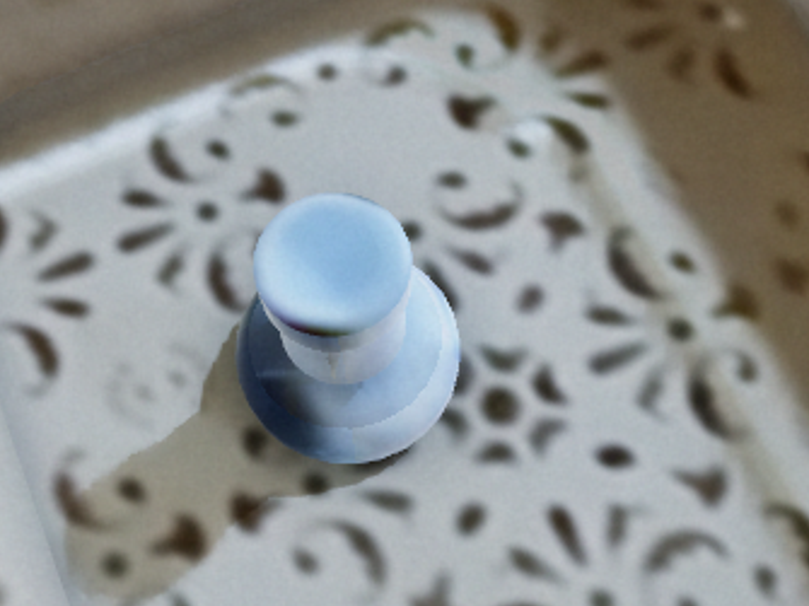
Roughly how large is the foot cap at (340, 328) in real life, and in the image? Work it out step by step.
Real span ≈ 3.2 cm
Endpoints: (246, 308), (458, 353)
Apparent span = √((458 - 246)² + (353 - 308)²) = 217 px
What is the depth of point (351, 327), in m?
0.119
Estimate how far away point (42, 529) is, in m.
0.148
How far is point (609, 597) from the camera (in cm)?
14.1
